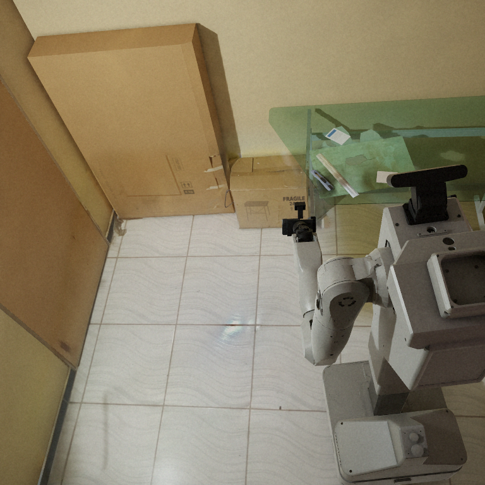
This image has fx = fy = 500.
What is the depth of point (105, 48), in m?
2.210
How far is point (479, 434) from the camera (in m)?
2.268
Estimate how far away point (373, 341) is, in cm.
169.2
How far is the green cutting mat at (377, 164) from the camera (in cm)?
227.5
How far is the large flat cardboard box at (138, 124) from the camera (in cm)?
272.1
